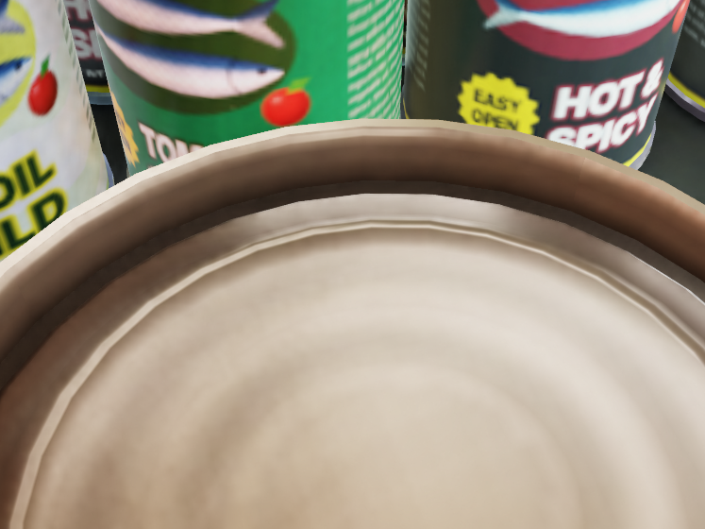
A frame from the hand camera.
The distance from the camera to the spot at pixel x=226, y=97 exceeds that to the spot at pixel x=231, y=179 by 3 inches.
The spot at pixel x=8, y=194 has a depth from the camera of 6 inches.
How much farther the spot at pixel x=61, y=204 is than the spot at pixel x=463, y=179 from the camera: 4 inches.
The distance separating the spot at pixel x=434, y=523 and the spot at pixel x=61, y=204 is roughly 5 inches.
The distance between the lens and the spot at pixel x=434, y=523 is 2 inches.
